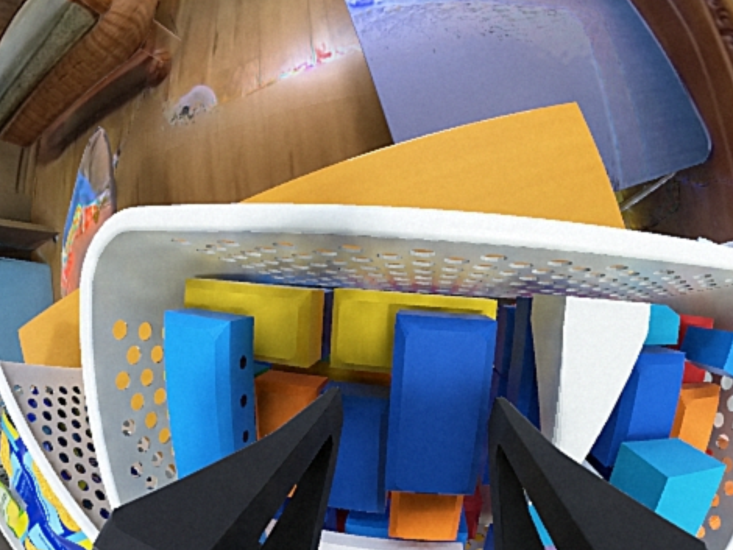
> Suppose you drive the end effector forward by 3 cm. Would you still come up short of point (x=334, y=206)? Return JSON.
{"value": false}
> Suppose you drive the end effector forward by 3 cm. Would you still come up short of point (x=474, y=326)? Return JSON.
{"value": false}
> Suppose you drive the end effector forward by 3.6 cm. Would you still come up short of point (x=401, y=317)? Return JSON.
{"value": false}
